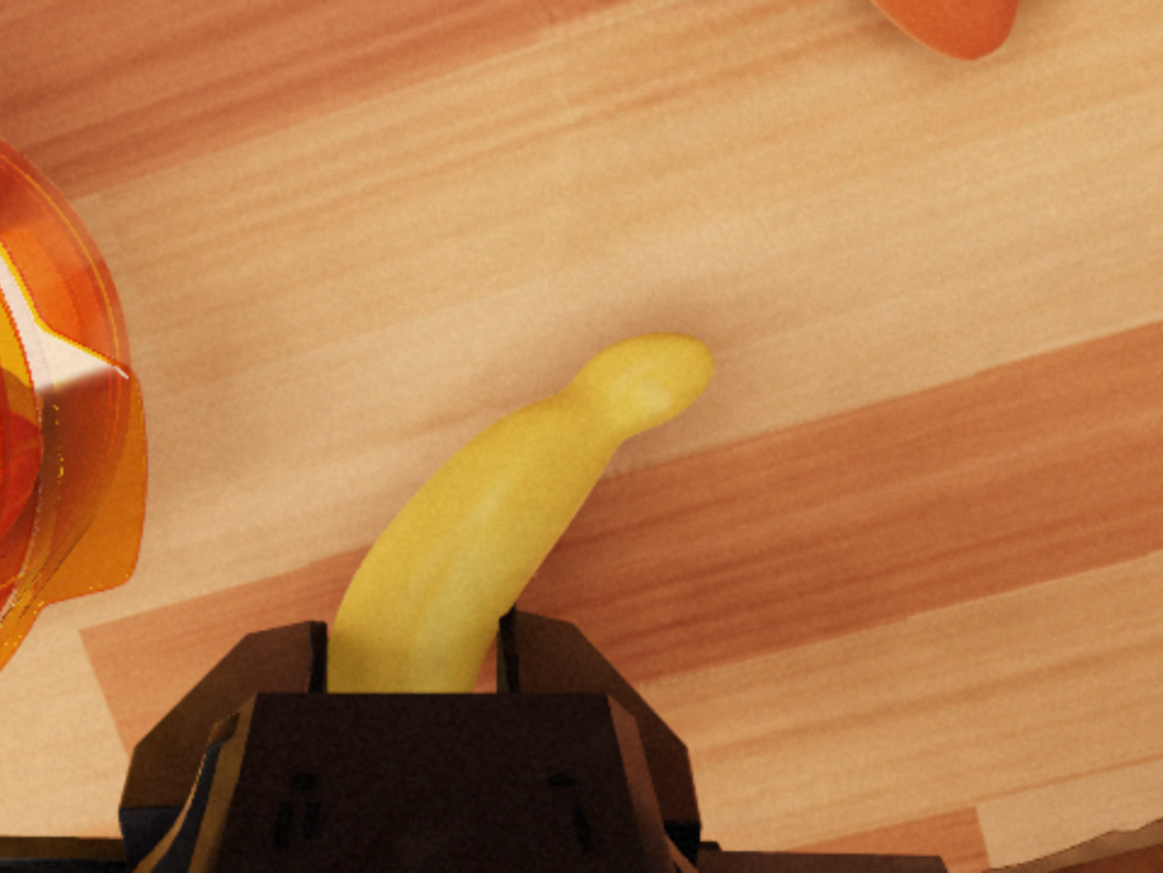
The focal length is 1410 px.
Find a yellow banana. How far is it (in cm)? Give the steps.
Pixel: (417, 619)
Edges: (446, 463), (552, 545)
Size in the image = sqrt((552 - 446)^2 + (545 - 463)^2) = 134 px
Actual size ≈ 1.5 cm
Distance from the camera = focal length * actual size / size in the image = 1410 * 1.5 / 134 = 15.8 cm
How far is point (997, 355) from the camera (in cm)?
18.3
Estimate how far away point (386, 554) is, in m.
0.154
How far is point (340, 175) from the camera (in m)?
0.186
